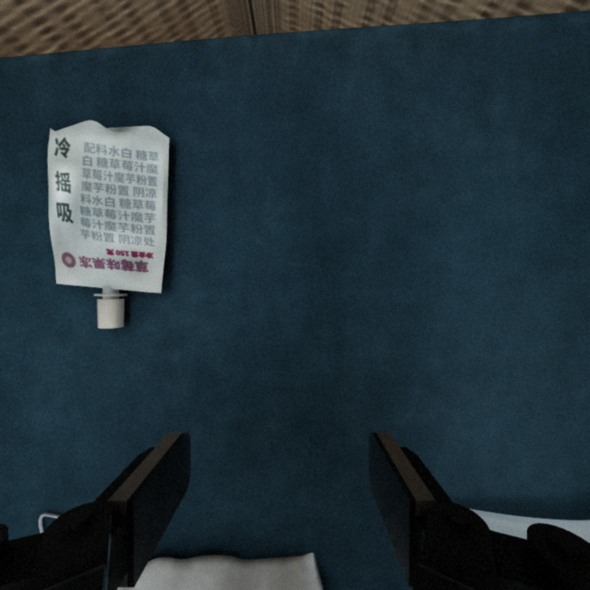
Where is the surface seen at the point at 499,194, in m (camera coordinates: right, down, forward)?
(0.150, -0.073, 0.205)

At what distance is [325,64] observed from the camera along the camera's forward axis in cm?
20.3

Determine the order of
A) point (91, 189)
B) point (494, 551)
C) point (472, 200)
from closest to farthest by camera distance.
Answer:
point (494, 551), point (91, 189), point (472, 200)

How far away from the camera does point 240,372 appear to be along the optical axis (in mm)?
208

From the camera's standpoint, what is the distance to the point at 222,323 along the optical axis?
0.681ft

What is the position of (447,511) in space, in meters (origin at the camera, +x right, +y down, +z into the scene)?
(0.035, 0.049, 0.064)

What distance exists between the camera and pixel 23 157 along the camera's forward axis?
206 millimetres

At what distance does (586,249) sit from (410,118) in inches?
6.32

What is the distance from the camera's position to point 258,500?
0.690ft

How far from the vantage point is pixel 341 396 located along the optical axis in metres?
0.208

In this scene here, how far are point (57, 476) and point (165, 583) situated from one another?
0.111 metres

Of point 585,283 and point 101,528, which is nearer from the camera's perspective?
point 101,528

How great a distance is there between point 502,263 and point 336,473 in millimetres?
198

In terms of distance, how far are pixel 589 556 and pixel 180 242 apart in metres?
0.227

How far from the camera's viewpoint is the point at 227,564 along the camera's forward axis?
0.202 m

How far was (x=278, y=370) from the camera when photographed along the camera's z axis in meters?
0.208

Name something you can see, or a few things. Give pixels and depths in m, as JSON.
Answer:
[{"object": "white spout pouch", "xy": [103, 165], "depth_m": 0.184}]

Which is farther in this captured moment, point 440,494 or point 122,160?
point 122,160
